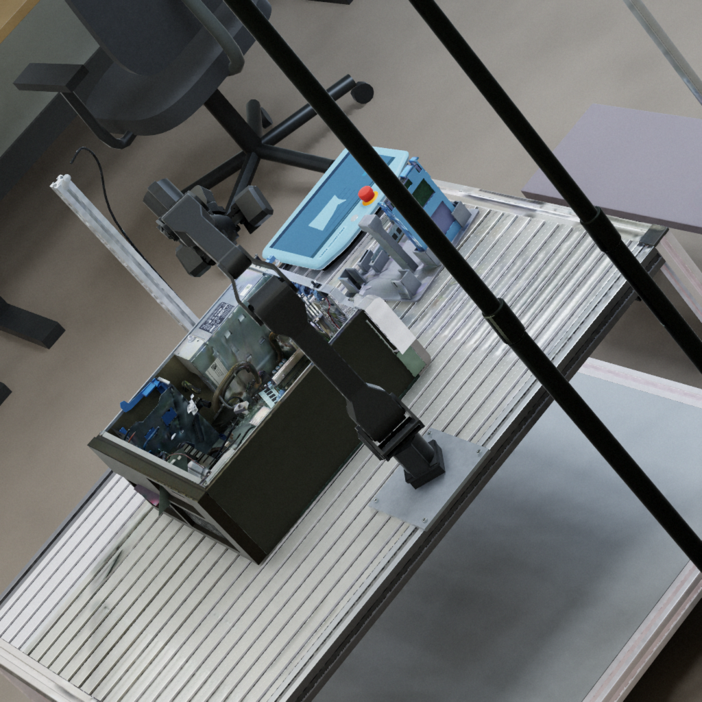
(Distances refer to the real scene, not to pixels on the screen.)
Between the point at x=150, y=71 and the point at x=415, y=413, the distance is 2.0m.
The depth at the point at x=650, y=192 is 4.7m.
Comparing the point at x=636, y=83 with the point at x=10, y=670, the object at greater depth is the point at x=636, y=83.
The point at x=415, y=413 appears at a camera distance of 4.1m.
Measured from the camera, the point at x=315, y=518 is 4.1m away.
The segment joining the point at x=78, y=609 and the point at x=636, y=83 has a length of 2.1m.
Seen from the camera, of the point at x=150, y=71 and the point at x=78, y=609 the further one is the point at x=150, y=71.
